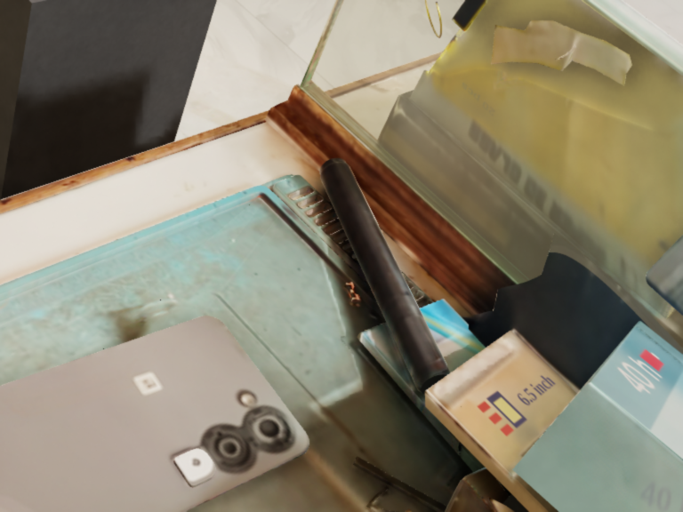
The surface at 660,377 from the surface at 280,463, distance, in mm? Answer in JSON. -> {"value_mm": 146}
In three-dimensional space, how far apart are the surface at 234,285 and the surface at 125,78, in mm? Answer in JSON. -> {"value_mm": 246}
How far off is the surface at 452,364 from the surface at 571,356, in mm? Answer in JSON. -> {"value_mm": 55}
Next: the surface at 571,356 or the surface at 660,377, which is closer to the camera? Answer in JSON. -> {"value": "surface at 660,377"}
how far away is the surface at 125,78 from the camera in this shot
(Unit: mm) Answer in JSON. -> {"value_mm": 626}
